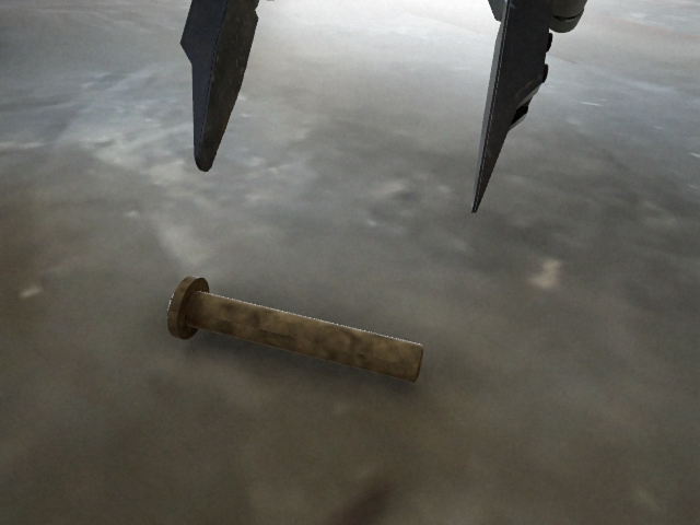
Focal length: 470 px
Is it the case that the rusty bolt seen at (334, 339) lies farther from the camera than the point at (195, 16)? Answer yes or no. no
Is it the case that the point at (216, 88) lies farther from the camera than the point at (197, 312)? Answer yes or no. yes
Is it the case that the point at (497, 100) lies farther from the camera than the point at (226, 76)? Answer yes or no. no
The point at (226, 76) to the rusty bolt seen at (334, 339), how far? around 8.9 cm
